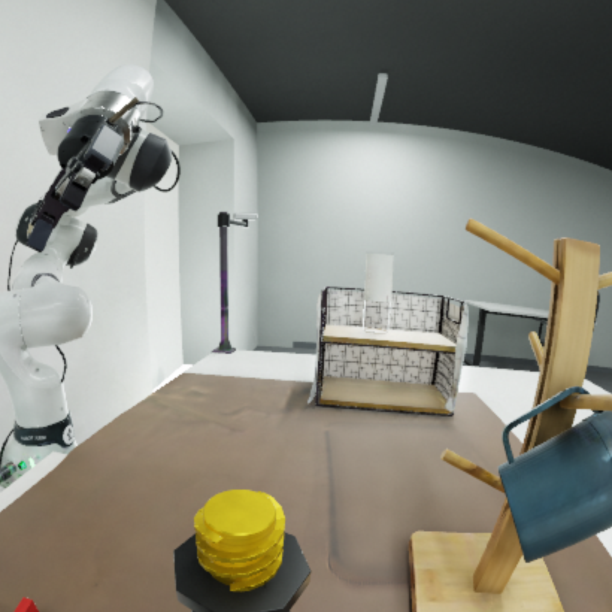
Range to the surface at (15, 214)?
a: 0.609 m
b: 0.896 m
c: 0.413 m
b
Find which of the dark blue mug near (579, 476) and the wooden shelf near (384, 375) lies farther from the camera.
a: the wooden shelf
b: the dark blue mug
a
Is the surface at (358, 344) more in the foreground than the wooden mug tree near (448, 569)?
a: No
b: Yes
a
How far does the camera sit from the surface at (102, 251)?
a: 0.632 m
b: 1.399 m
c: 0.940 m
b
